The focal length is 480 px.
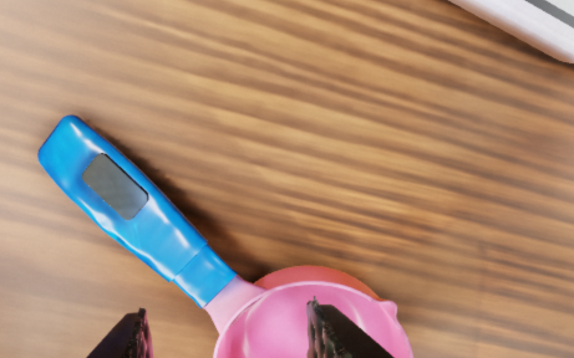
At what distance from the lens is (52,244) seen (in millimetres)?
176

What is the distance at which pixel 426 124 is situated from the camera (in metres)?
0.188

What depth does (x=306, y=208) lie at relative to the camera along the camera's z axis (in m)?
0.190

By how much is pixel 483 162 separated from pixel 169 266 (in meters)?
0.124

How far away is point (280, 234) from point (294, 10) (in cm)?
8.0

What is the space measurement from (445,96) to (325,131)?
0.043m

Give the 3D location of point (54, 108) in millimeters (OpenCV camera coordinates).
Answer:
(-82, -24, 161)

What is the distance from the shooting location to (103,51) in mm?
159

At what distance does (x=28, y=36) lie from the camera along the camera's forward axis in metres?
0.153

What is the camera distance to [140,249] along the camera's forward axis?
0.161 meters

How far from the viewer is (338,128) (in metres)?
0.182

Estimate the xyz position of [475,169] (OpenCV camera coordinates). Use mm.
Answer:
(69, -1, 197)

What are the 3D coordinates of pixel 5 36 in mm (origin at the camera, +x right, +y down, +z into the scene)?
(-92, -46, 151)

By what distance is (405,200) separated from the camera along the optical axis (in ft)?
0.644

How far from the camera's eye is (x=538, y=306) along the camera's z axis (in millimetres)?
225

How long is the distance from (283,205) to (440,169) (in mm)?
60

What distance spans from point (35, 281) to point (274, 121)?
11.6cm
